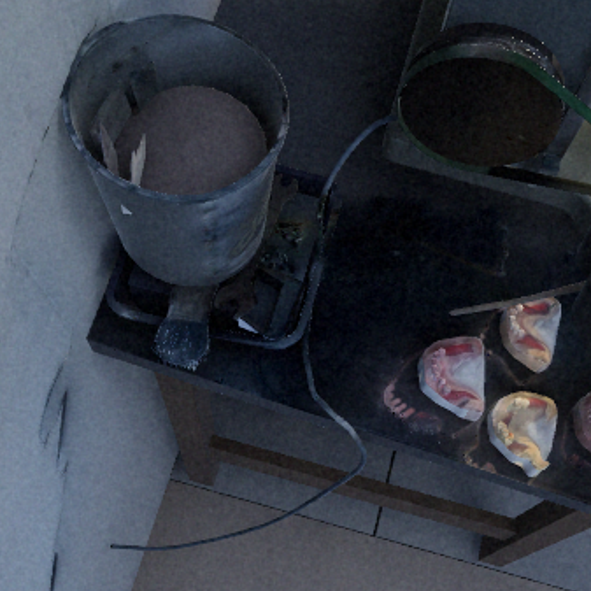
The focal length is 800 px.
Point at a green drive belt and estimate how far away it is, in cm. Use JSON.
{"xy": [549, 85], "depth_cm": 62.1}
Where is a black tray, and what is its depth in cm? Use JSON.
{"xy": [330, 211], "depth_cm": 77.9}
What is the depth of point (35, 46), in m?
0.506
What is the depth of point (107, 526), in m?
1.061
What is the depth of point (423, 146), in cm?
73.0
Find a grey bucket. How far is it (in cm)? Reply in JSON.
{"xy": [200, 200], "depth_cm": 54.8}
